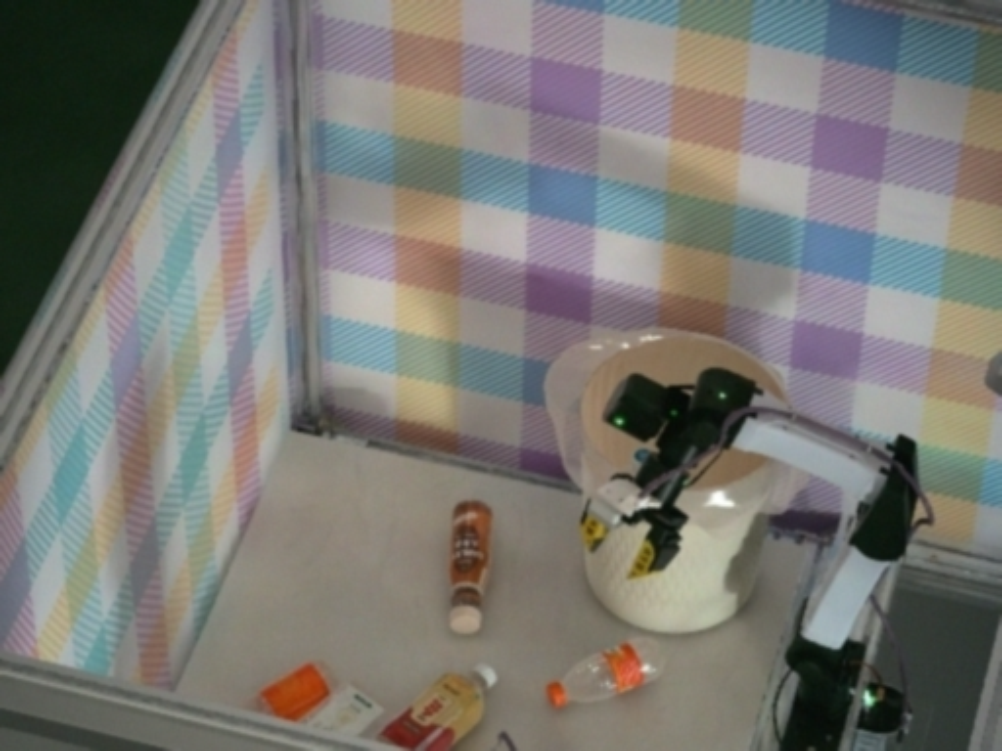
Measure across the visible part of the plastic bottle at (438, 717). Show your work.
Actual size: about 7.1 cm
Edge pixels: (420, 696), (458, 739)
Size in pixels = sqrt((458 - 420)^2 + (739 - 696)^2) = 57 px
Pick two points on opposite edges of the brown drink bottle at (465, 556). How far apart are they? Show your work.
Actual size: about 5.5 cm
Edge pixels: (448, 556), (491, 558)
Size in pixels = sqrt((491 - 448)^2 + (558 - 556)^2) = 43 px
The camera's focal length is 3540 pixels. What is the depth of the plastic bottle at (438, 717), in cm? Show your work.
Distance from the camera = focal length * actual size / size in pixels = 3540 * 7.1 / 57 = 440.9 cm
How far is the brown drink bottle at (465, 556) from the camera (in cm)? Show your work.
Distance from the camera = focal length * actual size / size in pixels = 3540 * 5.5 / 43 = 452.8 cm
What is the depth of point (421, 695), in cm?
437.0
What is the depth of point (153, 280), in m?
3.979
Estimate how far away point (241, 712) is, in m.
3.254
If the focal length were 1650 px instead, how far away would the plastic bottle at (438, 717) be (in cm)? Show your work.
Distance from the camera = focal length * actual size / size in pixels = 1650 * 7.1 / 57 = 205.5 cm
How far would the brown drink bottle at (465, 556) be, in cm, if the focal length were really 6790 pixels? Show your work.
Distance from the camera = focal length * actual size / size in pixels = 6790 * 5.5 / 43 = 868.5 cm
